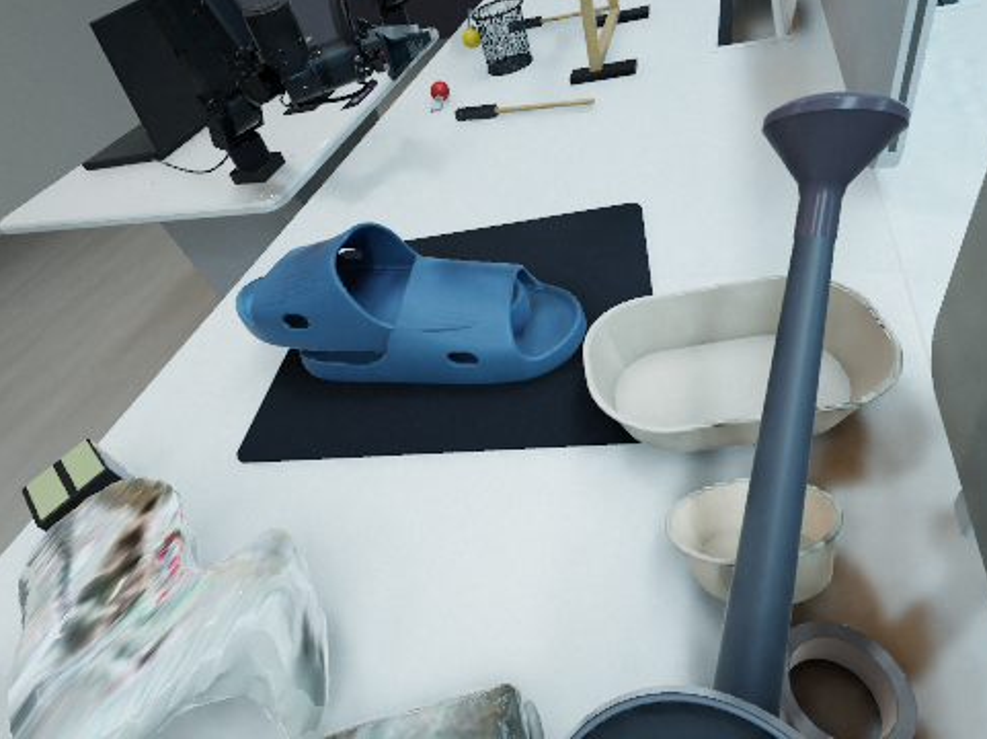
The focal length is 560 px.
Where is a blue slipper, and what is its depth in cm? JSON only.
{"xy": [458, 333], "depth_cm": 44.4}
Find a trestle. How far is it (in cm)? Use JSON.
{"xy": [614, 70], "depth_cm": 83.1}
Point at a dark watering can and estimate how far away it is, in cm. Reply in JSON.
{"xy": [776, 495], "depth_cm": 22.7}
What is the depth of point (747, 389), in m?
0.388
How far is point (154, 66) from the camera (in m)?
1.105
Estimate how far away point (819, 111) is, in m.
0.207
